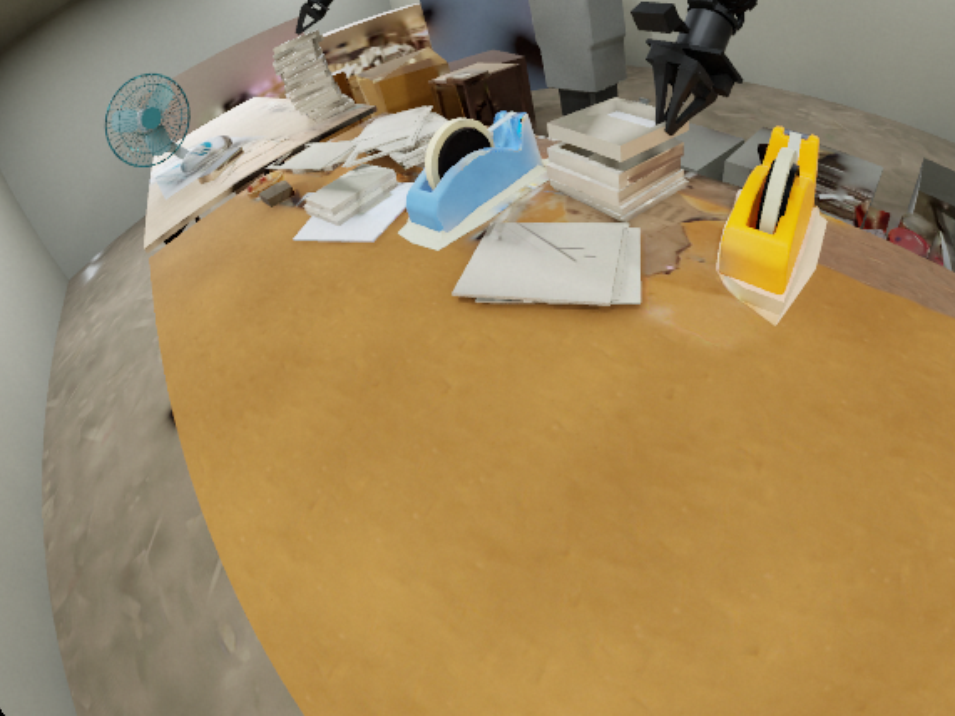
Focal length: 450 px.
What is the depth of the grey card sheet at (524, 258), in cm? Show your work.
Actual span ~ 14.8 cm
Endpoints: (473, 255), (616, 264)
Apparent span = sqrt((616 - 473)**2 + (264 - 255)**2) = 143 px
Distance = focal length * actual span / apparent span = 450 * 14.8 / 143 = 46.6 cm
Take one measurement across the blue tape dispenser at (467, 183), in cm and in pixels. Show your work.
Actual span ~ 21.6 cm
Endpoints: (399, 229), (535, 139)
Apparent span = sqrt((535 - 399)**2 + (229 - 139)**2) = 163 px
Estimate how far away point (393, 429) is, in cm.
33.9
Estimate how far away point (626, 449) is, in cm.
29.3
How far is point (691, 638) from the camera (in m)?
0.194
